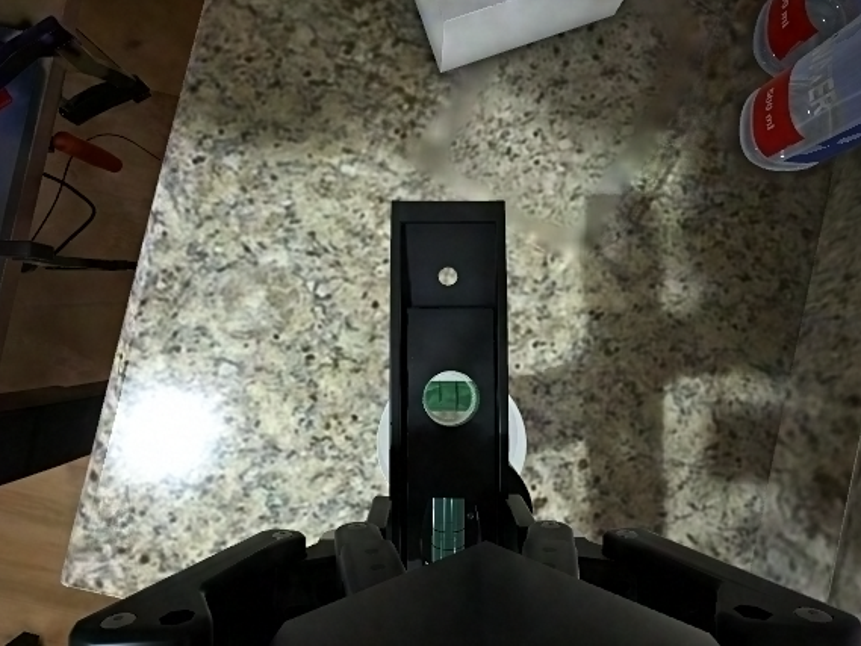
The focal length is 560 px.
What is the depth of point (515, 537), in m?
0.162
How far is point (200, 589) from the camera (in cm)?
11.1
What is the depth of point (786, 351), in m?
0.406
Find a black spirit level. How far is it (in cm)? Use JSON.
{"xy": [421, 439], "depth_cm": 18.6}
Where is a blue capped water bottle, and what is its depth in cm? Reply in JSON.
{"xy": [839, 108], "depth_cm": 31.4}
